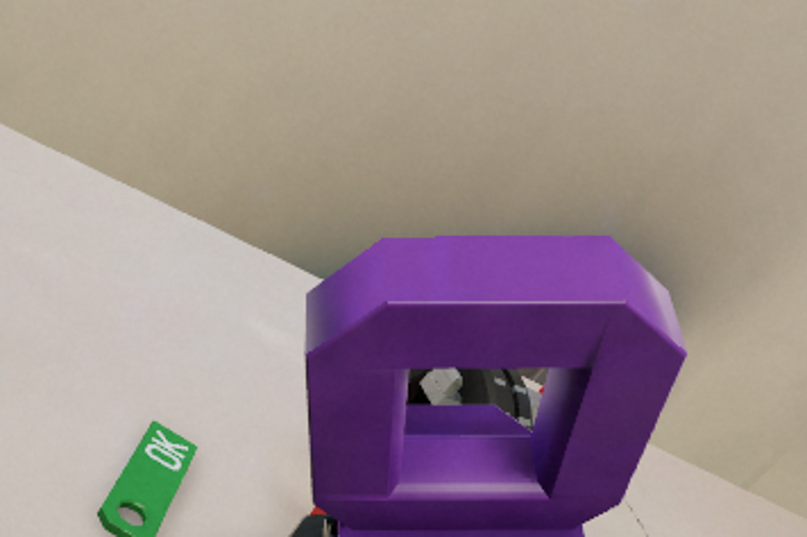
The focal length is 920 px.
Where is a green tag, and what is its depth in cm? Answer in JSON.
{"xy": [157, 474], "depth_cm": 42.6}
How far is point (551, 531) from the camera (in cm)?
7.5
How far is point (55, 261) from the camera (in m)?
0.534
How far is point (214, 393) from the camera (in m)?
0.520
